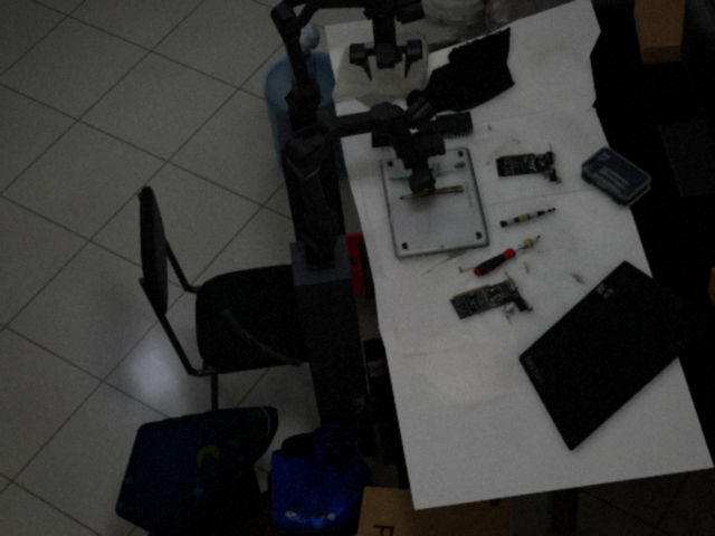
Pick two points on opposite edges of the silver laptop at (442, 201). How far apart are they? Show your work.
True size: about 22.9 cm
Edges: (387, 210), (479, 195)
Size in pixels = sqrt((479 - 387)^2 + (210 - 195)^2) = 93 px
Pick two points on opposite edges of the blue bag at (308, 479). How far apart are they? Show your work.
True size: about 25.0 cm
Edges: (271, 481), (371, 476)
Size in pixels = sqrt((371 - 271)^2 + (481 - 476)^2) = 100 px
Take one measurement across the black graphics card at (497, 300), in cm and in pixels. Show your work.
True size: about 15.4 cm
Edges: (460, 318), (518, 291)
Size in pixels = sqrt((518 - 460)^2 + (318 - 291)^2) = 64 px
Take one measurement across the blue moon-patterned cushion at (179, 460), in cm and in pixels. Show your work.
True size: about 42.5 cm
Edges: (120, 517), (237, 407)
Size in pixels = sqrt((237 - 120)^2 + (517 - 407)^2) = 161 px
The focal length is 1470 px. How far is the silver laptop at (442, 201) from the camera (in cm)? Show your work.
Distance from the camera = focal length * true size / size in pixels = 1470 * 22.9 / 93 = 362.0 cm
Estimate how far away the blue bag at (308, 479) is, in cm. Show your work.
Distance from the camera = focal length * true size / size in pixels = 1470 * 25.0 / 100 = 367.5 cm
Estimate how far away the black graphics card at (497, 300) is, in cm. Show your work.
Distance from the camera = focal length * true size / size in pixels = 1470 * 15.4 / 64 = 353.7 cm
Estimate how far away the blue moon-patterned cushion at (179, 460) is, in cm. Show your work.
Distance from the camera = focal length * true size / size in pixels = 1470 * 42.5 / 161 = 388.0 cm
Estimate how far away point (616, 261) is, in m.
3.481
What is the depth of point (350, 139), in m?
3.817
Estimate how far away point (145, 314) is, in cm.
453.6
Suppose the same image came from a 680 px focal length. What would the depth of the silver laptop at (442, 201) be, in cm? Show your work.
Distance from the camera = focal length * true size / size in pixels = 680 * 22.9 / 93 = 167.4 cm
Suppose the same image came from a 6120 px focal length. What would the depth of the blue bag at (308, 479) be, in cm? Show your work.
Distance from the camera = focal length * true size / size in pixels = 6120 * 25.0 / 100 = 1530.0 cm
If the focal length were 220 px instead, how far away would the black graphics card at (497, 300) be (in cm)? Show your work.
Distance from the camera = focal length * true size / size in pixels = 220 * 15.4 / 64 = 52.9 cm
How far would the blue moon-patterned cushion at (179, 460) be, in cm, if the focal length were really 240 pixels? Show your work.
Distance from the camera = focal length * true size / size in pixels = 240 * 42.5 / 161 = 63.4 cm
